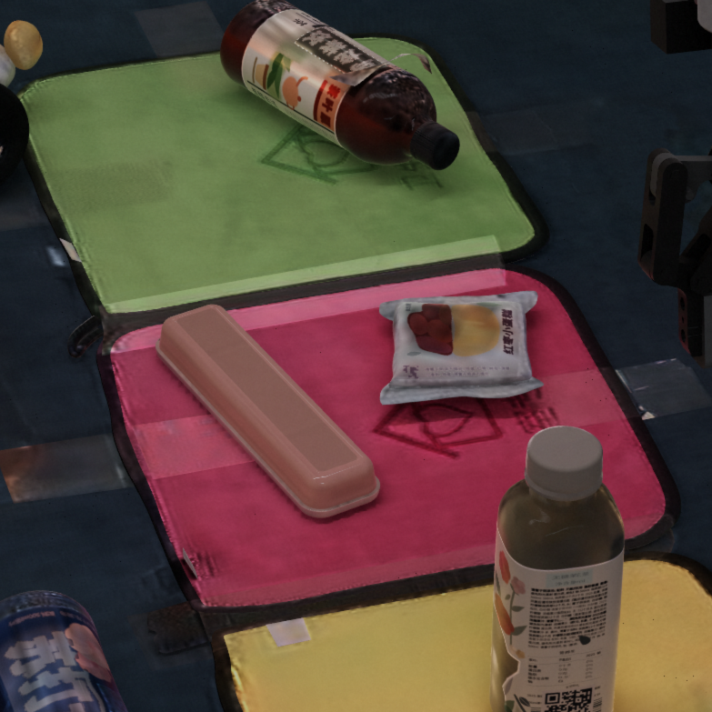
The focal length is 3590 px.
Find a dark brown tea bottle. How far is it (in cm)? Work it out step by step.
Location: (301, 73)
Edge pixels: (301, 123), (353, 39)
Apparent span = √((353 − 301)² + (123 − 39)²) = 99 px
Physical span ≈ 6.5 cm
Depth = focal length × physical span ÷ apparent span = 3590 × 6.5 ÷ 99 = 235.7 cm
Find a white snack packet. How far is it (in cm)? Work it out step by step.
Location: (493, 341)
Edge pixels: (394, 351), (526, 343)
Apparent span = √((526 − 394)² + (351 − 343)²) = 132 px
Physical span ≈ 8.0 cm
Depth = focal length × physical span ÷ apparent span = 3590 × 8.0 ÷ 132 = 217.6 cm
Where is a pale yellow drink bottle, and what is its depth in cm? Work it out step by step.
Location: (574, 666)
Edge pixels: (492, 601), (621, 608)
Apparent span = √((621 − 492)² + (608 − 601)²) = 129 px
Physical span ≈ 6.7 cm
Depth = focal length × physical span ÷ apparent span = 3590 × 6.7 ÷ 129 = 186.5 cm
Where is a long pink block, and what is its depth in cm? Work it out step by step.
Location: (341, 471)
Edge pixels: (239, 434), (294, 381)
Apparent span = √((294 − 239)² + (434 − 381)²) = 76 px
Physical span ≈ 4.6 cm
Depth = focal length × physical span ÷ apparent span = 3590 × 4.6 ÷ 76 = 217.3 cm
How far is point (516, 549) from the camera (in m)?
1.817
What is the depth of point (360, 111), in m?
2.313
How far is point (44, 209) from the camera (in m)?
2.310
